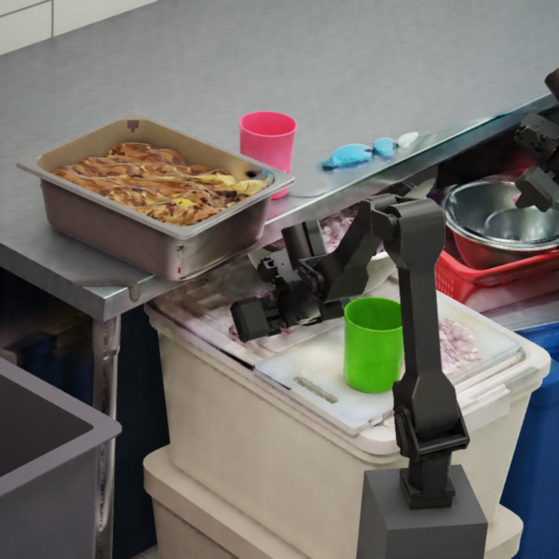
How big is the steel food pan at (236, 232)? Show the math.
Real size: about 34.4 cm
Edge pixels: (40, 150), (259, 239)
Size in pixels = sqrt((259 - 40)^2 + (239 - 150)^2) = 236 px
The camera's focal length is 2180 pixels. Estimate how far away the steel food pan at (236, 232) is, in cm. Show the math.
Distance from the camera = focal length * real size / size in pixels = 2180 * 34.4 / 236 = 317.8 cm
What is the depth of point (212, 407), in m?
3.40
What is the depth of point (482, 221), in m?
3.71
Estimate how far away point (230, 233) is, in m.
3.08
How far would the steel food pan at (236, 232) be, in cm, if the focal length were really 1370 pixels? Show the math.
Distance from the camera = focal length * real size / size in pixels = 1370 * 34.4 / 236 = 199.7 cm
